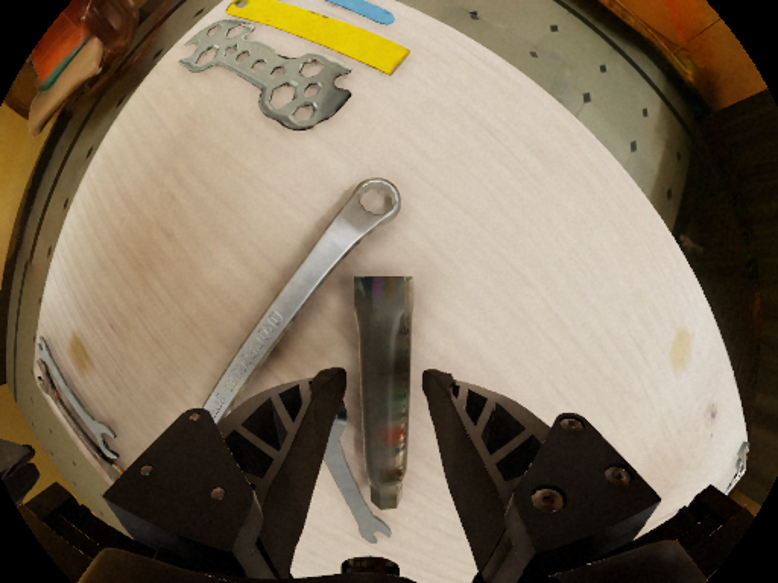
Q: Operator question: how far should I jog the arm left/right and up/down to center on the silver ring wrench at [348, 228]? A rough figure will do.
A: left by 1 centimetre / up by 6 centimetres
Q: Which way and how far, horizontally and vertically, to line the fingers up with the grey open end wrench at [338, 466]? A rough figure will do.
A: left by 2 centimetres / down by 6 centimetres
Q: Given the wrist camera frame, should the end effector be moved up or down to point directly at the multi hole flat spanner at [338, 97]?
A: up
